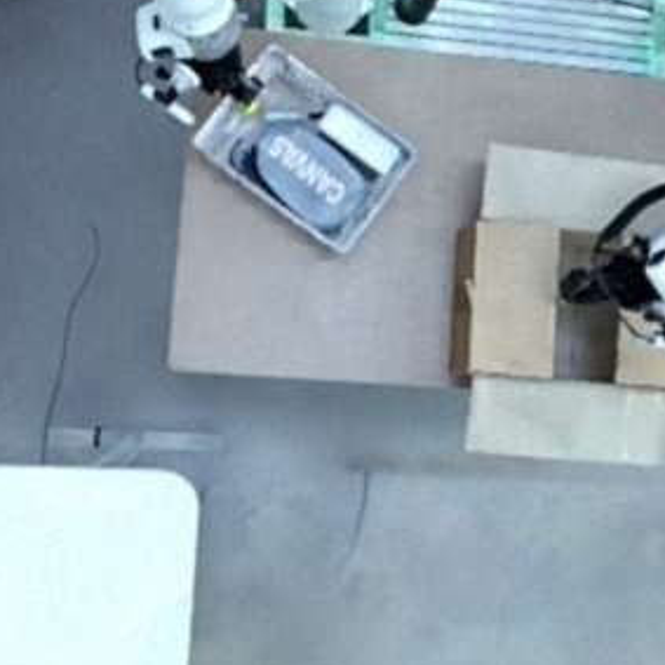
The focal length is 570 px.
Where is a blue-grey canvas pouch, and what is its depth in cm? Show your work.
Position in the image: (278, 168)
Edges: (258, 140), (359, 215)
Size in pixels = √((359 − 258)² + (215 − 140)²) = 126 px
Actual size ≈ 20.4 cm
Distance = focal length × actual size / size in pixels = 570 × 20.4 / 126 = 92.3 cm
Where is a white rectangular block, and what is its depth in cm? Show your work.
Position in the image: (332, 128)
Edges: (322, 118), (389, 168)
Size in pixels = √((389 − 322)² + (168 − 118)²) = 84 px
Actual size ≈ 13.5 cm
Distance = focal length × actual size / size in pixels = 570 × 13.5 / 84 = 91.6 cm
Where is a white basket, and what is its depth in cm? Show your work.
Position in the image: (287, 97)
Edges: (254, 111), (380, 205)
Size in pixels = √((380 − 254)² + (205 − 111)²) = 157 px
Actual size ≈ 27.3 cm
Distance = focal length × actual size / size in pixels = 570 × 27.3 / 157 = 99.1 cm
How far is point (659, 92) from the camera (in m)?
1.049
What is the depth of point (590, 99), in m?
1.032
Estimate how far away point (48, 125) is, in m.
1.803
